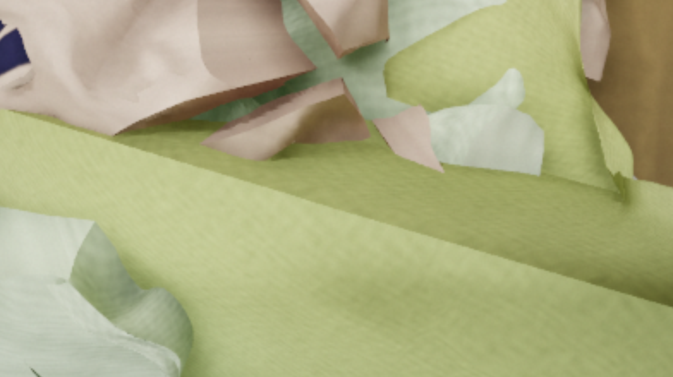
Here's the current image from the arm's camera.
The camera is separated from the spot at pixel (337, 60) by 22.3 centimetres.
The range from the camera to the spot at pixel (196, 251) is 18.6 centimetres.
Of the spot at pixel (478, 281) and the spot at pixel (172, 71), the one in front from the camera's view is the spot at pixel (478, 281).
